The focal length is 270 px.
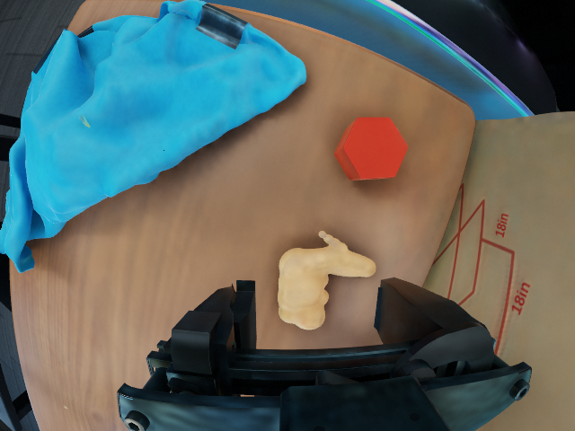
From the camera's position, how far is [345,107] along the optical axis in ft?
0.492

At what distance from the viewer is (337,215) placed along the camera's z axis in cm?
15.6

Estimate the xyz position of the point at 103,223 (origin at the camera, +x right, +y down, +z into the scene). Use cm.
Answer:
(-12.5, 0.5, 15.7)

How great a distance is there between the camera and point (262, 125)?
0.496ft

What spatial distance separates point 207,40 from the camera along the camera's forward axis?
0.136 metres

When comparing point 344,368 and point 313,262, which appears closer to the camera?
point 344,368

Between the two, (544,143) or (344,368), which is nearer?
(344,368)

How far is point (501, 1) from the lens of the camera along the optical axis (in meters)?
0.357

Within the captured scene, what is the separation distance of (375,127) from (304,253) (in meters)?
0.074

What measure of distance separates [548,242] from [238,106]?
0.171 m

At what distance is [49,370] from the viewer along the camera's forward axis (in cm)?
17.2

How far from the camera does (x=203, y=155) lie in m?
0.153

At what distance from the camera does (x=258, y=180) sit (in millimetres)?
154

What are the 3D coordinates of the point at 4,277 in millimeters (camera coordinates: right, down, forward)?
(-677, 150, 388)

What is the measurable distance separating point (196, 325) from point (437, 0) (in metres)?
0.643

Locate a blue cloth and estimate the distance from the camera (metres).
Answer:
(146,87), 0.132 metres

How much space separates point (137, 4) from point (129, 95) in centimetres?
9.6

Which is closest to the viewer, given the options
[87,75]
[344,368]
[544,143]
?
[344,368]
